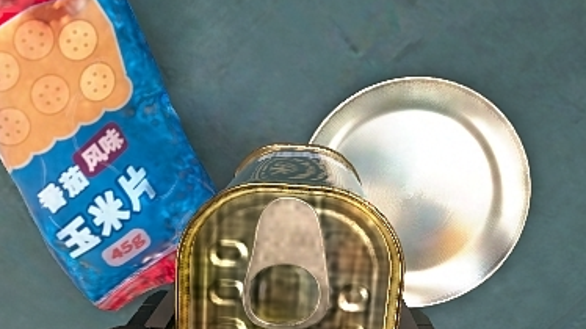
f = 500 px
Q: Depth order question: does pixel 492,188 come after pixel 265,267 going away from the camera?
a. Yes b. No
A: a.
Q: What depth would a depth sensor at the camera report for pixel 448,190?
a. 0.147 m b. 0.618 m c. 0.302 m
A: c.
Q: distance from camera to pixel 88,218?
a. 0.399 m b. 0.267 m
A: b.
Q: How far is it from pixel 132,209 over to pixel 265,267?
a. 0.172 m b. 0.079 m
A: a.
